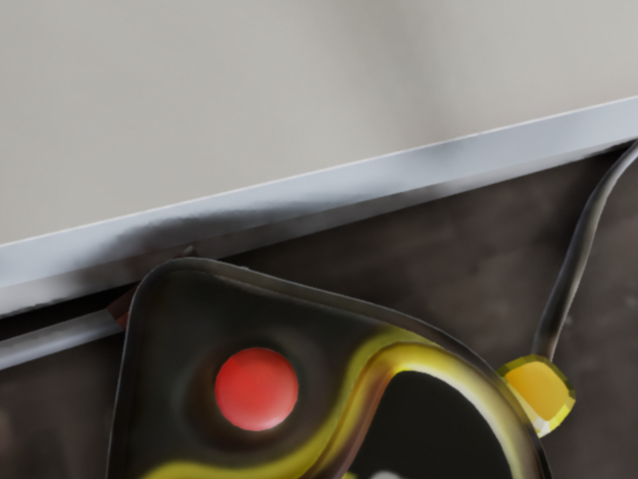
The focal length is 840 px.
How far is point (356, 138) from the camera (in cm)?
14.2
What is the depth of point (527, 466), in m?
0.125
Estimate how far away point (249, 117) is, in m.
0.143
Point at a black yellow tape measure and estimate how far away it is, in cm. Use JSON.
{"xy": [375, 476], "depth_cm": 12.5}
